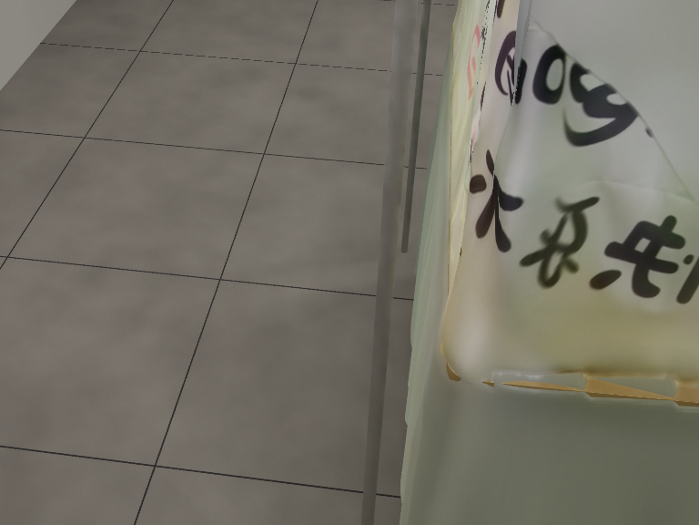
- Next, the distance between the point at (x=24, y=403) and the point at (x=373, y=201). Measure in m. Number only.
= 1.14
- I want to know how far the point at (x=45, y=154) is from the camera. Measure in m. Number only.
= 2.69
- Estimate the distance from the camera to the point at (x=18, y=367). Measure in m. Number only.
= 2.02
- Give me the range from the camera to the point at (x=306, y=181). Measure in m. Number only.
= 2.61
- Tell me how far into the scene the point at (x=24, y=403) sits, measured from the camera. Measure in m. Number only.
= 1.94
